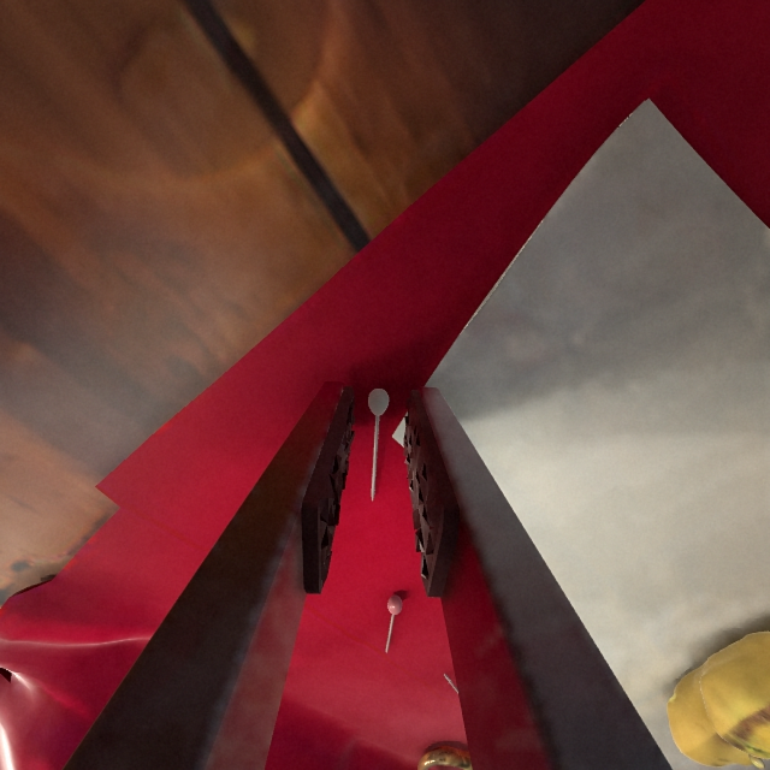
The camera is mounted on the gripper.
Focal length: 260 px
left or right for point column 568, row 274 Answer: right
Tell me whether point column 625, row 675 is left or right of the end effector. Answer: right
Looking at this frame, should the TCP go left to align with point column 440, row 332? Answer: no
Point column 440, row 332 — how far ahead of the fingertips along the approach axis (m)? Round it. Answer: 0.01
For this image, determine the depth of point column 568, row 274. Answer in m. Round it. Answer: 0.07
Where along the depth axis is point column 625, row 675, counting from the camera (m)? Round it. Answer: 0.16
